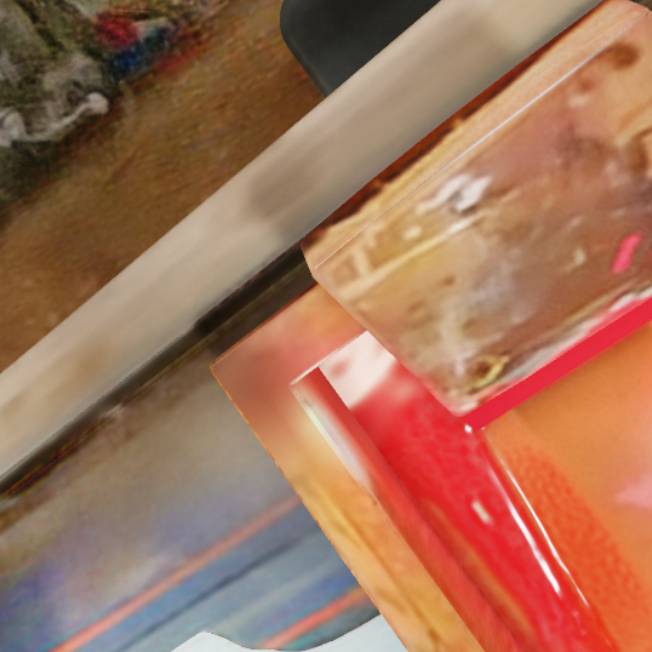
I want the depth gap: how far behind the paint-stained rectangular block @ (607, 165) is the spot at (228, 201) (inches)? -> Depth difference is 4 inches.
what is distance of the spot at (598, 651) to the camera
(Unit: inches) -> Approximately 10 inches.
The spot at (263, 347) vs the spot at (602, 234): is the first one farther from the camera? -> Yes
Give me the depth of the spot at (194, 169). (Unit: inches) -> The spot at (194, 169) sits about 48 inches away.
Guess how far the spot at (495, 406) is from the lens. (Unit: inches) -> I'd estimate 9 inches.
